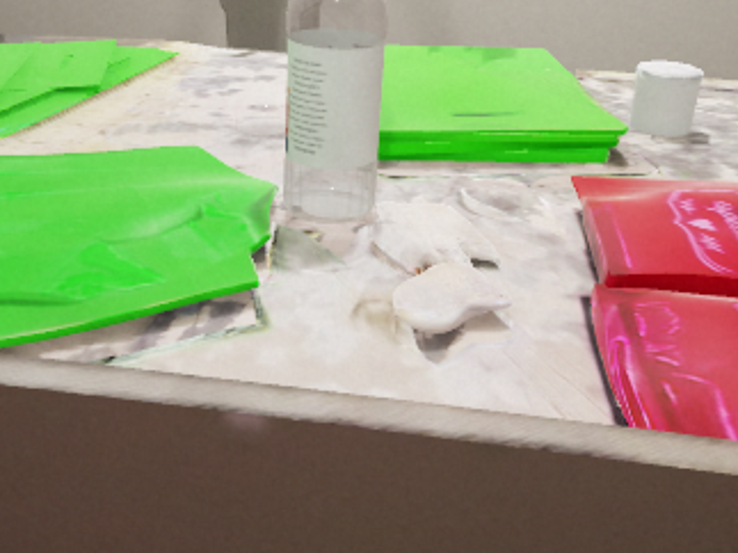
From this vantage point, how far off is the clear bottle near column 337, row 23? Answer in centimeters. Number only.
Answer:
62.1
Depth-wise, which is further back, the green bag near column 37, row 110 or the spot at pixel column 330, row 455?
Answer:
green bag near column 37, row 110
Determine the additional camera distance of the spot at pixel column 243, row 254 over the spot at pixel column 727, row 490. Answer in centimeters. Number only.
Answer:
31.9
How far is the green bag near column 37, row 110 to the clear bottle near column 337, row 23? Answer in centimeters. Number only.
Answer:
48.3
i need the depth for the spot at pixel column 177, row 483
Answer in centimeters. Number only.
Answer:
32.8
What's the range from the camera to the spot at pixel column 544, row 74? Answer in centimeters. Number only.
Answer:
105.7
Estimate the camera's range to the spot at pixel column 307, row 163. Answer in centimeters. Number only.
Answer:
67.8
